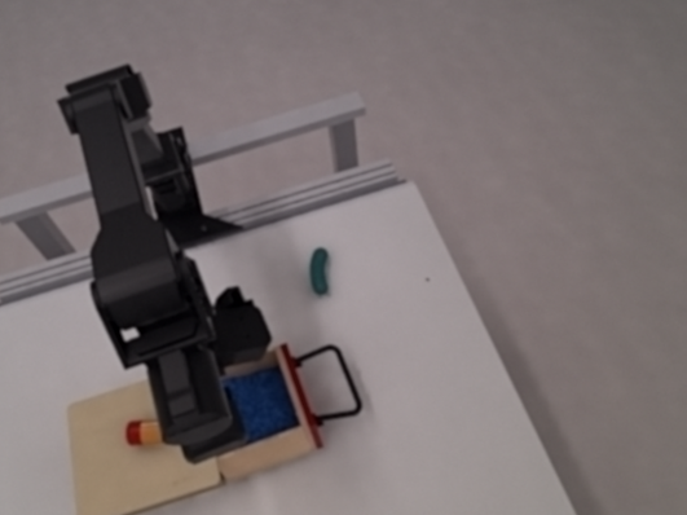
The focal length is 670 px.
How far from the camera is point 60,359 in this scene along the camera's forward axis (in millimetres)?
922

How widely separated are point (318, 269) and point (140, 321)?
1.518 ft

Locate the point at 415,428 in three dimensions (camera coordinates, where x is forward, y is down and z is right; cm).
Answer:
(83.8, 21.3, 8.9)

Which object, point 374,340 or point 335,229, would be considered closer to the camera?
point 374,340

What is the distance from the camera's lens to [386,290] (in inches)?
37.13

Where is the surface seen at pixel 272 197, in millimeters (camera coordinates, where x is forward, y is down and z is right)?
(1031, -94, -111)

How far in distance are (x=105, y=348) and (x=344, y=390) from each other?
1.141 feet

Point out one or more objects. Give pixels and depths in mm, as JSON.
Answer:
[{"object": "drawer", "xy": [281, 452], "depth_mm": 789}, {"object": "green toy cucumber", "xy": [318, 259], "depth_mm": 950}]

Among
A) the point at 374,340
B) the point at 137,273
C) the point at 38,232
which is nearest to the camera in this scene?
the point at 137,273

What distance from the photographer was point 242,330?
0.636 m

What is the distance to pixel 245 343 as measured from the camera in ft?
2.060

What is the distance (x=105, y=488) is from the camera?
0.720 meters

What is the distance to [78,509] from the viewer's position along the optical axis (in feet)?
2.330

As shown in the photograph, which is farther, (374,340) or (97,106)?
(374,340)

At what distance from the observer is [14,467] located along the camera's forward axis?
33.20 inches

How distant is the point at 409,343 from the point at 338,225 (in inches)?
8.56

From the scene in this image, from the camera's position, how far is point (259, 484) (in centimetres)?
81.4

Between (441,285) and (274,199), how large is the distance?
28.9 cm
